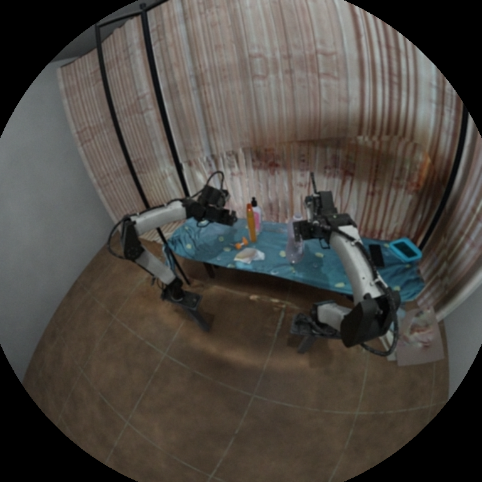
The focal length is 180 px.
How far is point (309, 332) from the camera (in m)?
0.58
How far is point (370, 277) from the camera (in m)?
0.27
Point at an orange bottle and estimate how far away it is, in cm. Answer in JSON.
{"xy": [248, 210], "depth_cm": 87.1}
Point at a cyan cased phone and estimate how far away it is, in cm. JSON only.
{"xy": [399, 245], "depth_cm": 73.9}
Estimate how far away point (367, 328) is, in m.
0.24
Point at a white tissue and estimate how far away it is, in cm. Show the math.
Location: (247, 252)
Endpoints: (236, 254), (264, 257)
Span in the image = √((264 − 236)² + (257 − 254)²) = 28 px
Physical span ≈ 14.8 cm
Depth = focal length × physical span / span in the image = 180 × 14.8 / 28 = 95.1 cm
